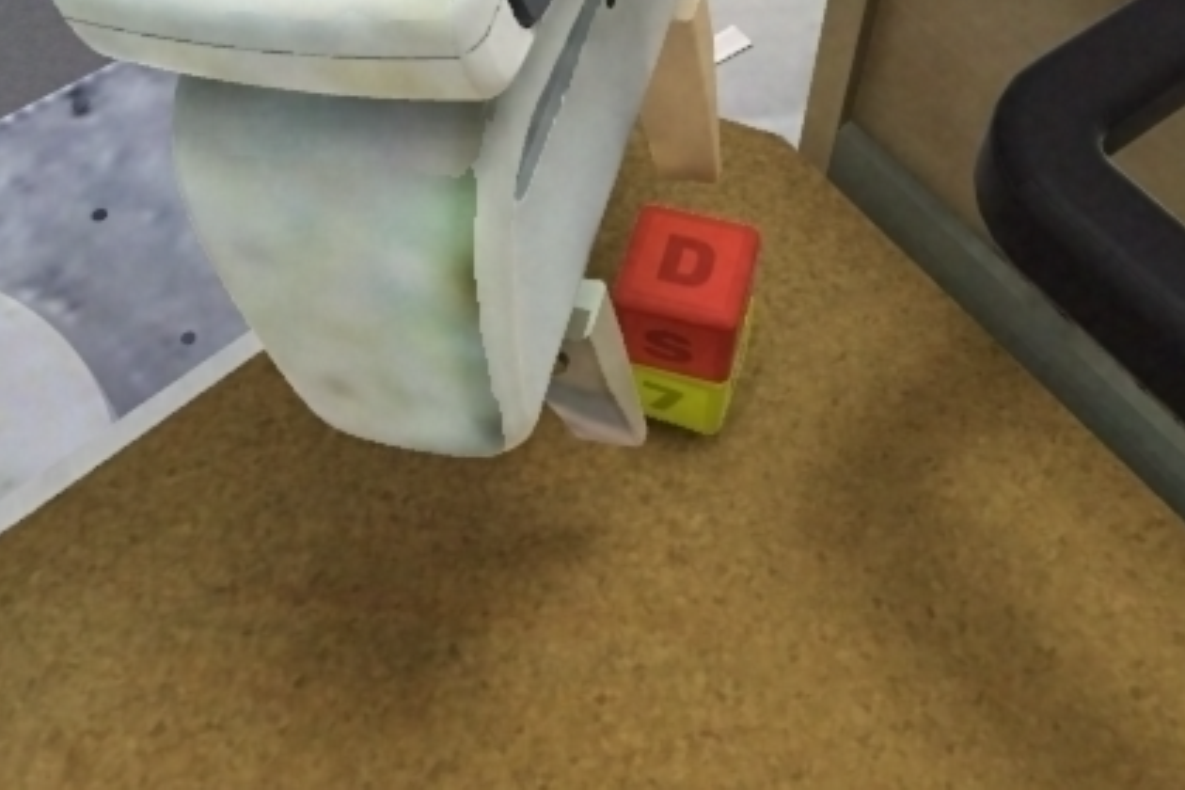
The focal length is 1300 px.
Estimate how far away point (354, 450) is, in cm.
39.3
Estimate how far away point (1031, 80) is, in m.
0.266
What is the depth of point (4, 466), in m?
0.587
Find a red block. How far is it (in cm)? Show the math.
Pixel: (675, 252)
Endpoints: (663, 372), (702, 214)
Apparent size = sqrt((702 - 663)**2 + (372 - 214)**2) = 163 px
Actual size ~ 4.5 cm
Distance from the camera = focal length * actual size / apparent size = 1300 * 4.5 / 163 = 35.9 cm
